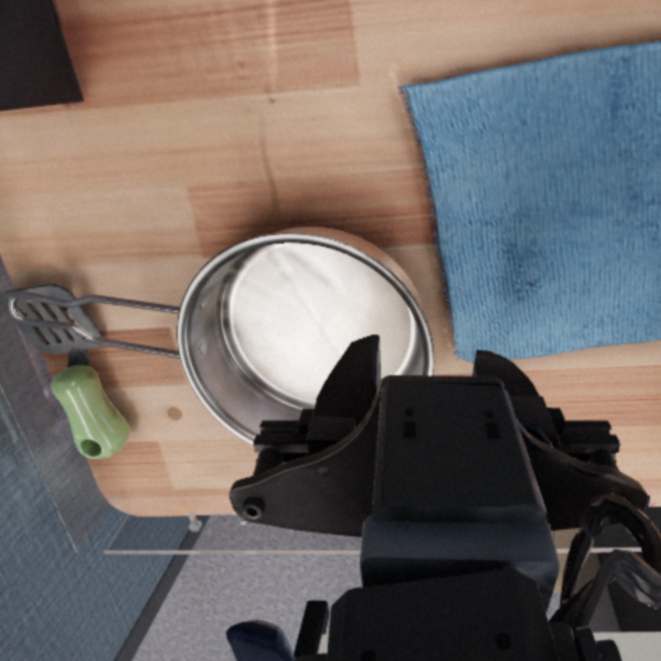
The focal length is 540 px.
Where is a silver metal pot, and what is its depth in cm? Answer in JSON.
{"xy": [289, 282], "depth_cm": 22.5}
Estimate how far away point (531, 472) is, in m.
0.094
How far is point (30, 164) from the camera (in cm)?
21.5
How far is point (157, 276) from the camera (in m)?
0.230
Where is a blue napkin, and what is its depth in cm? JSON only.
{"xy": [629, 178], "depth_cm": 19.4}
